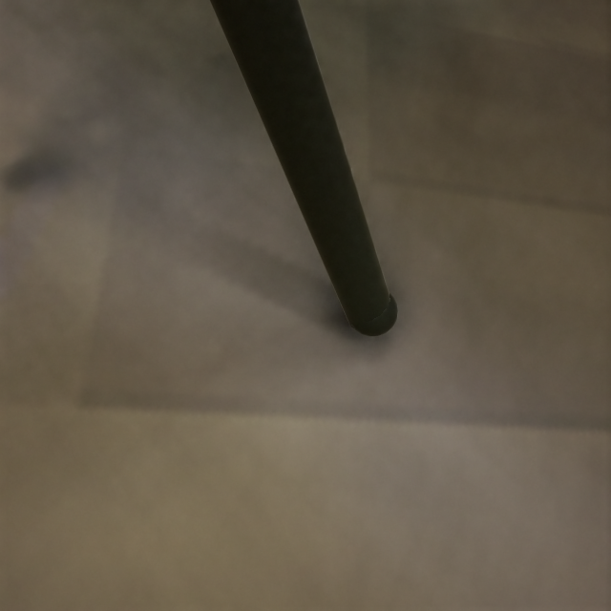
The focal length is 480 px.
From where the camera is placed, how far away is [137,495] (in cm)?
13.8

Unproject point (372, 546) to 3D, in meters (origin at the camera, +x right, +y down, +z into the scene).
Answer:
(0.020, 0.073, 0.147)

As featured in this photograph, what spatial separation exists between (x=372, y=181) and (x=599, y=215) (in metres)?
0.103

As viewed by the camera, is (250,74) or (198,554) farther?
(198,554)

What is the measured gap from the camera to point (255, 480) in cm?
14.6

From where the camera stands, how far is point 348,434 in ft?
0.512

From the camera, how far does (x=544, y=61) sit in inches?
9.24

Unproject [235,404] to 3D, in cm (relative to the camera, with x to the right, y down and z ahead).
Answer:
(-2.2, 3.1, 15.2)

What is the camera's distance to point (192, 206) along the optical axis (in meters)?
0.170

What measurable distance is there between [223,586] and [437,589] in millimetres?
64

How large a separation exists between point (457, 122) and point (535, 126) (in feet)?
0.128

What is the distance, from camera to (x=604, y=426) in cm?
17.7

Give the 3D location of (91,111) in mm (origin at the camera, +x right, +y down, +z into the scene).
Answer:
(-77, -70, 174)

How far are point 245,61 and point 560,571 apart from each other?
0.574ft

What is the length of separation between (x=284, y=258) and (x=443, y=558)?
11.0 centimetres

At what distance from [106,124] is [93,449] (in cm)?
11.2

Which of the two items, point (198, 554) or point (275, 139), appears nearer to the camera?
point (275, 139)

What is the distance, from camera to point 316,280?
0.562ft

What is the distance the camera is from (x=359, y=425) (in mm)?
158

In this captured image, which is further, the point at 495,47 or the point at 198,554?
the point at 495,47

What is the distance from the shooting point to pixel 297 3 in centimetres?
9.1

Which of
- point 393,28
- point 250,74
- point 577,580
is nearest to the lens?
point 250,74

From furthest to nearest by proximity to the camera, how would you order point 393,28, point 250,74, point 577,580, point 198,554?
point 393,28 > point 577,580 > point 198,554 > point 250,74
